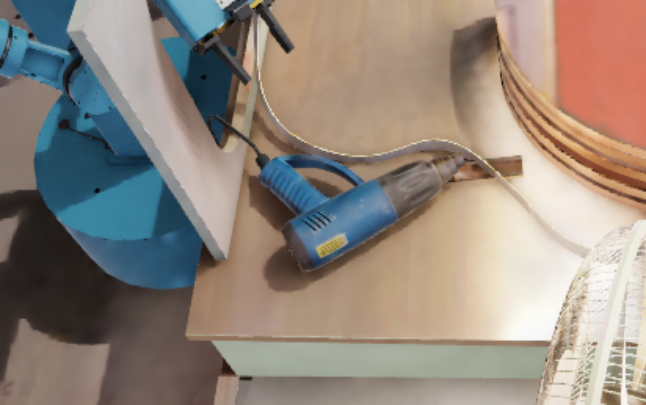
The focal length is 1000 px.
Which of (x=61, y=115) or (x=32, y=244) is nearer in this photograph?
(x=61, y=115)

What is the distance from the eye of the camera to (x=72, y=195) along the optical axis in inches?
87.67

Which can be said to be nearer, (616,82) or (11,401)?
(616,82)

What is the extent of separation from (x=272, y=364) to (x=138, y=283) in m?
0.896

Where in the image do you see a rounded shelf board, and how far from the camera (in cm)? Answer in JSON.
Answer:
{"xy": [634, 87], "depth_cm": 129.5}

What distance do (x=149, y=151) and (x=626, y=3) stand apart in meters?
0.679

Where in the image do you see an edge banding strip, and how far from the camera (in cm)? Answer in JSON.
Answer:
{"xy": [518, 198], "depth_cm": 137.0}

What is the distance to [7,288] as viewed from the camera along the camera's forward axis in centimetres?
249.7

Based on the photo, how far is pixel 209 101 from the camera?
2288mm

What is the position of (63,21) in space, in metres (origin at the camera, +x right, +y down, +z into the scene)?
(-0.473, -0.330, 1.869)

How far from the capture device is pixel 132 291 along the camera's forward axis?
2412 mm

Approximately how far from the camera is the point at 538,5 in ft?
4.601

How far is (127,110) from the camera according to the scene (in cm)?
114.2

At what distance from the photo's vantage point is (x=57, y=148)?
7.578 feet

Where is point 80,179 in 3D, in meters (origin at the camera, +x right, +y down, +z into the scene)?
(-0.534, -0.050, 2.246)

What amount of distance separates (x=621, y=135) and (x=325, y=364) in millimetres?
543

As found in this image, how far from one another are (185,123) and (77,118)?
113.0 centimetres

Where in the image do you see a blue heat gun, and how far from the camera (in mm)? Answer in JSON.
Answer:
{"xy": [339, 226], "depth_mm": 1339}

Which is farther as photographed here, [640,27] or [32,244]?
[32,244]

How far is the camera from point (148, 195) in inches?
85.92
